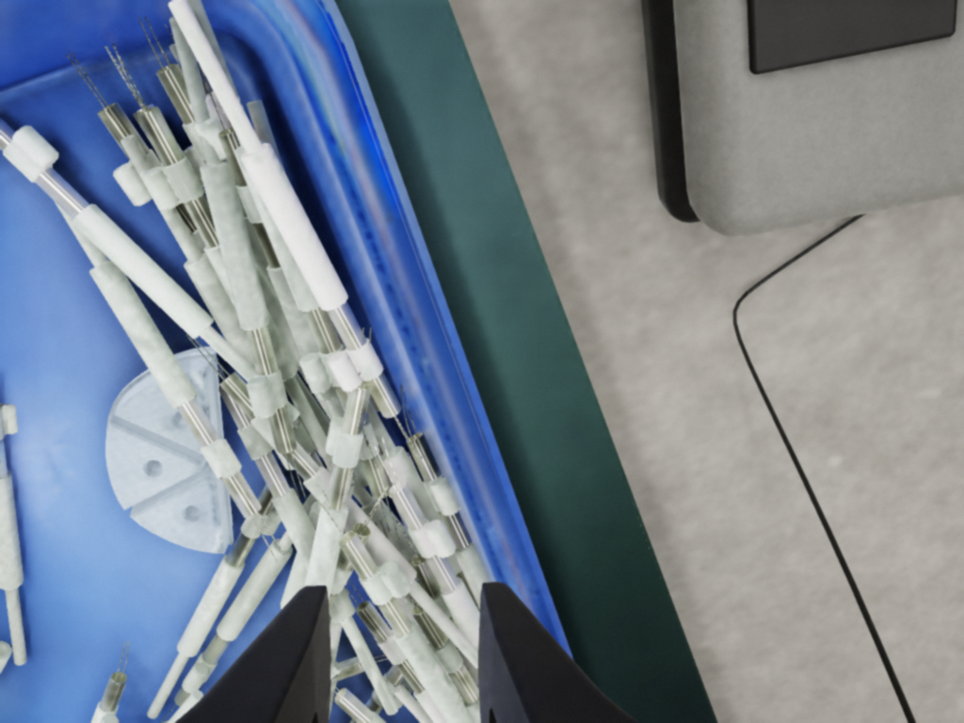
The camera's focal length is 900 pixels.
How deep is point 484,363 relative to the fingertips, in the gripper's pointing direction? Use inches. 2.6 inches more.
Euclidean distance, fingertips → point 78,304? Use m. 0.087 meters, roughly.
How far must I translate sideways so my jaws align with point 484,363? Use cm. Should be 1.5 centimeters right.
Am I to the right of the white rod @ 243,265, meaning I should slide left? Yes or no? Yes.
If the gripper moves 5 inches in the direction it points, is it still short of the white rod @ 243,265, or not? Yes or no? No.
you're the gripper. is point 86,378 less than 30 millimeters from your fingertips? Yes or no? No.
